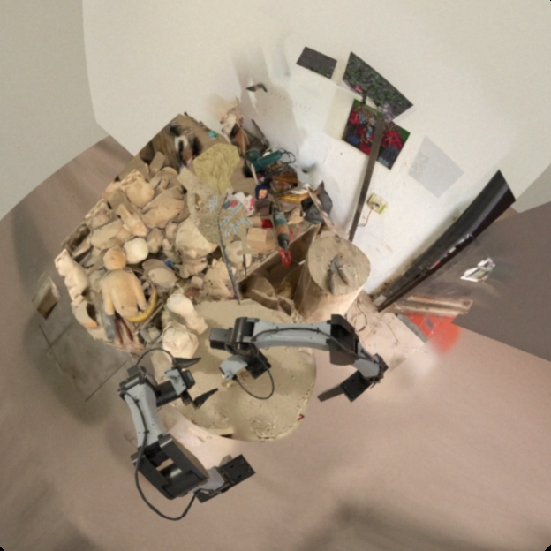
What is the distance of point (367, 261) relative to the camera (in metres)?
1.222

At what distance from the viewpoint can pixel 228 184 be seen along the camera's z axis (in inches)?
27.49

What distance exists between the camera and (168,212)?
1172 millimetres

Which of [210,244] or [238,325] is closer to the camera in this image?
[238,325]

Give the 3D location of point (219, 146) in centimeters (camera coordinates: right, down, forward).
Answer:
(-15.7, -36.3, 67.9)

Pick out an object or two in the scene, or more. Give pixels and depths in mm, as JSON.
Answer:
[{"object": "tan stump block", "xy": [325, 249], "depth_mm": 1254}, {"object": "flat decorative puppet", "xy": [227, 221], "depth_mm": 763}]

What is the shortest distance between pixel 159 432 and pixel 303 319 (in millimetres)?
1107

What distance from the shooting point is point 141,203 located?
1246 millimetres

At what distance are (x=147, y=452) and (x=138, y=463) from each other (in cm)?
3.8

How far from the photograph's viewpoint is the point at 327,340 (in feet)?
1.883

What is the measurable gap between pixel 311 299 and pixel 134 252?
0.863 m

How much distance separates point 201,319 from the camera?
88.2 centimetres

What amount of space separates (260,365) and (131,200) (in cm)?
109.3

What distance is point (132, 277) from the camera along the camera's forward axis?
1.025 m

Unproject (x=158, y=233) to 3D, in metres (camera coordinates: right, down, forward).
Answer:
(-0.539, -0.192, 1.139)

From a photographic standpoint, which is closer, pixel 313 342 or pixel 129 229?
pixel 313 342

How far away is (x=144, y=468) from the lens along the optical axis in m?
0.333

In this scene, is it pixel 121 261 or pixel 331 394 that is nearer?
pixel 121 261
